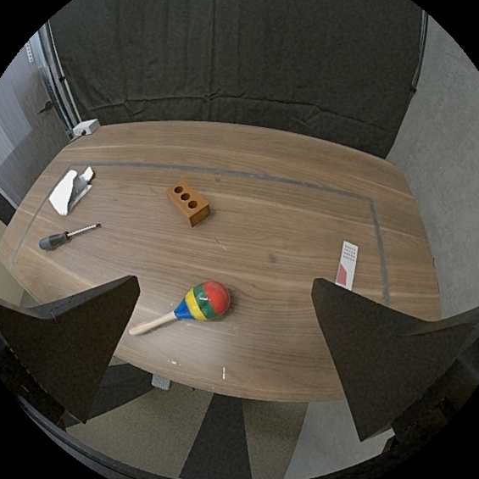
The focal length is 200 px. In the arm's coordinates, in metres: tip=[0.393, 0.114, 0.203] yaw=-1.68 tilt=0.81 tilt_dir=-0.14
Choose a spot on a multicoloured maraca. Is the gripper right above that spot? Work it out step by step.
Multicoloured maraca: at (211, 298)
Going straight down, the gripper lands at: (231, 323)
Gap right in the picture ~ -0.029 m
Gap up in the picture ~ 0.031 m
Picture right, in the arm's axes = (cos(yaw), sin(yaw)) = (cos(-1.68), sin(-1.68)) = (-0.109, -0.994)
Picture up, in the arm's axes = (-sin(yaw), cos(yaw)) = (0.994, -0.109)
Move = gap right * picture right + gap up * picture up = -0.029 * (-0.109, -0.994) + 0.031 * (0.994, -0.109) = (0.034, 0.025) m
Goal = tip + move = (0.393, 0.114) + (0.034, 0.025) = (0.427, 0.139) m
Length of the move = sqrt(0.034**2 + 0.025**2) = 0.042 m
Lined up (within 0.02 m)? 0.042 >= 0.02, so no
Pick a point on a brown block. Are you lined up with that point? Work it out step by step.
Brown block: at (194, 215)
Going straight down, the gripper lands at: (231, 323)
Gap right in the picture ~ -0.076 m
Gap up in the picture ~ 0.195 m
Picture right, in the arm's axes = (cos(yaw), sin(yaw)) = (cos(-1.68), sin(-1.68)) = (-0.109, -0.994)
Picture up, in the arm's axes = (-sin(yaw), cos(yaw)) = (0.994, -0.109)
Move = gap right * picture right + gap up * picture up = -0.076 * (-0.109, -0.994) + 0.195 * (0.994, -0.109) = (0.202, 0.054) m
Goal = tip + move = (0.393, 0.114) + (0.202, 0.054) = (0.595, 0.168) m
Length of the move = sqrt(0.202**2 + 0.054**2) = 0.209 m
Lined up (within 0.02 m)? 0.209 >= 0.02, so no
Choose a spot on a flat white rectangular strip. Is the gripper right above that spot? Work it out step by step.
Flat white rectangular strip: at (345, 264)
Going straight down, the gripper lands at: (231, 323)
Gap right in the picture ~ 0.230 m
Gap up in the picture ~ 0.101 m
Picture right, in the arm's axes = (cos(yaw), sin(yaw)) = (cos(-1.68), sin(-1.68)) = (-0.109, -0.994)
Picture up, in the arm's axes = (-sin(yaw), cos(yaw)) = (0.994, -0.109)
Move = gap right * picture right + gap up * picture up = 0.230 * (-0.109, -0.994) + 0.101 * (0.994, -0.109) = (0.075, -0.240) m
Goal = tip + move = (0.393, 0.114) + (0.075, -0.240) = (0.468, -0.126) m
Length of the move = sqrt(0.075**2 + (-0.240)**2) = 0.251 m
Lined up (within 0.02 m)? 0.251 >= 0.02, so no
